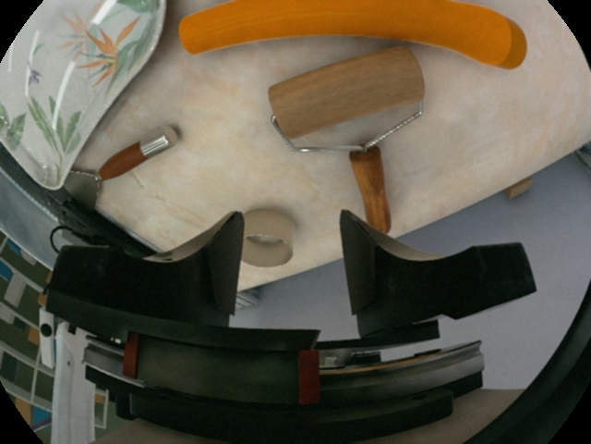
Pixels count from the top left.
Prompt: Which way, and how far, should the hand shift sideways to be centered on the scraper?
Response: 5.8 in left

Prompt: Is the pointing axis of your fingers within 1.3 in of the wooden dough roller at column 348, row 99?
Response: No

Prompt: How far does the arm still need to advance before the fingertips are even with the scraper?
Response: 2.3 in

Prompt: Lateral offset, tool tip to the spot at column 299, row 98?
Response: 0.2 in right

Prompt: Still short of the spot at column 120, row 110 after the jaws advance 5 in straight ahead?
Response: No

